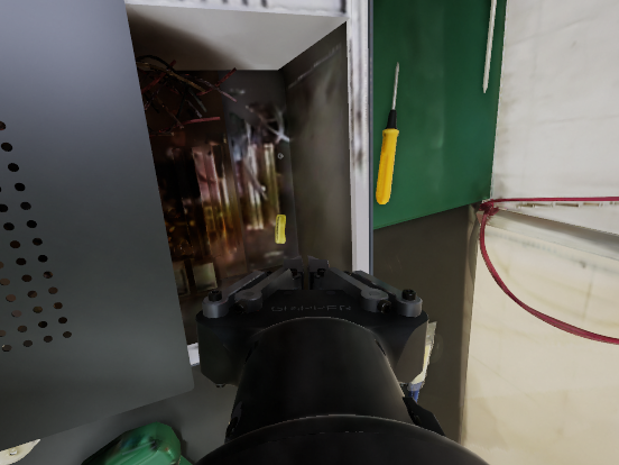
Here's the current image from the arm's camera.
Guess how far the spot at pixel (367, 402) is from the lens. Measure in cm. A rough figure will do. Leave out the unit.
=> 6
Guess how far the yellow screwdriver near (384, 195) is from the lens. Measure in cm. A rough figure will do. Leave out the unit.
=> 40
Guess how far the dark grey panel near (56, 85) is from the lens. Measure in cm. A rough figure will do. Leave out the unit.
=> 13
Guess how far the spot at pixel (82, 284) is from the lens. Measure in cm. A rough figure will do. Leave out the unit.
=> 16
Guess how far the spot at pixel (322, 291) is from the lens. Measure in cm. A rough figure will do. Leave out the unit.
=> 14
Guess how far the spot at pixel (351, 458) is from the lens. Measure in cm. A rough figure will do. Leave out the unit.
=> 4
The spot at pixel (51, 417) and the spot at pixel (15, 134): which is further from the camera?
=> spot at pixel (51, 417)
